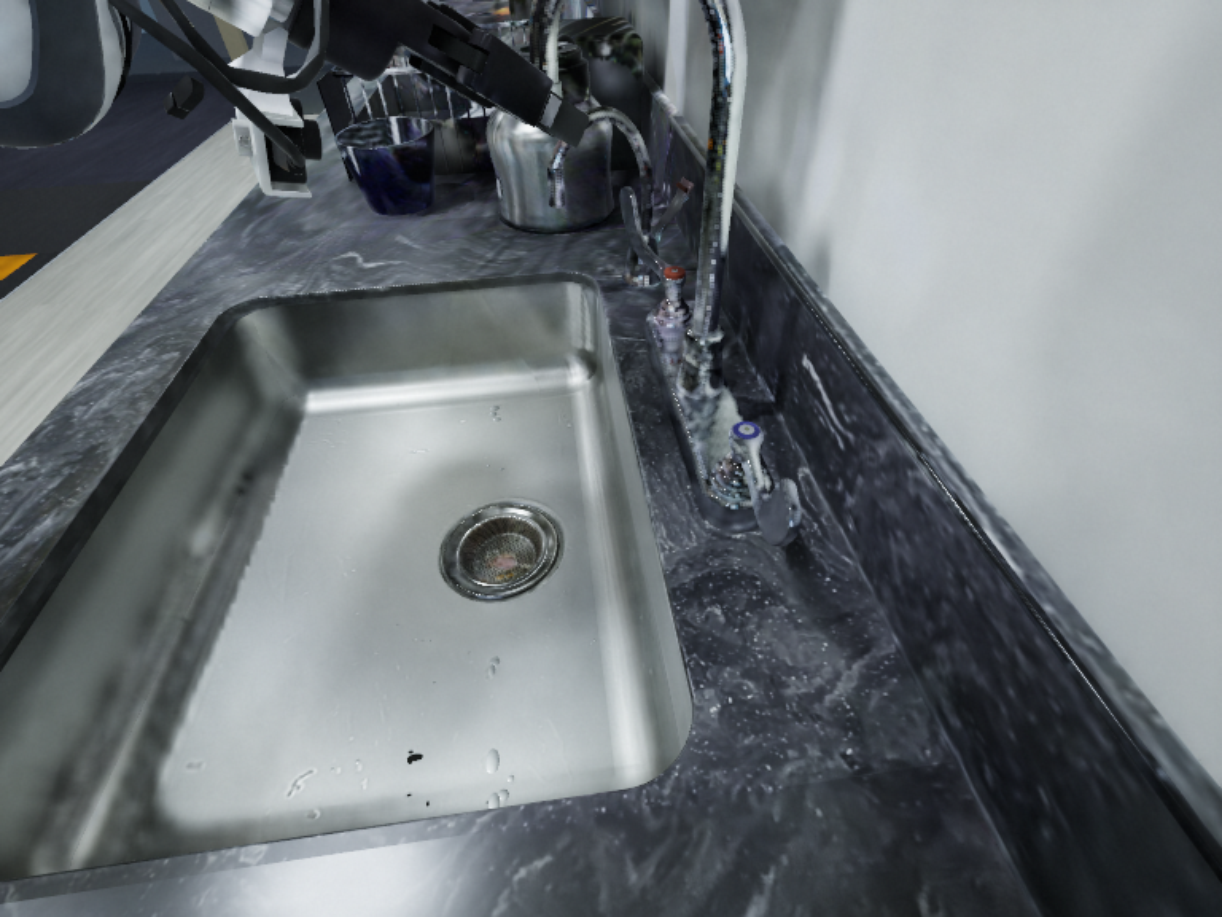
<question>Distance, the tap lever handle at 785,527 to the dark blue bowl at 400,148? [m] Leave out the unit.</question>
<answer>0.694</answer>
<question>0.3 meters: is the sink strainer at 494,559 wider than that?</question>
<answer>No</answer>
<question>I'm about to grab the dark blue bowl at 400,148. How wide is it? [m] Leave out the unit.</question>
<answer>0.106</answer>
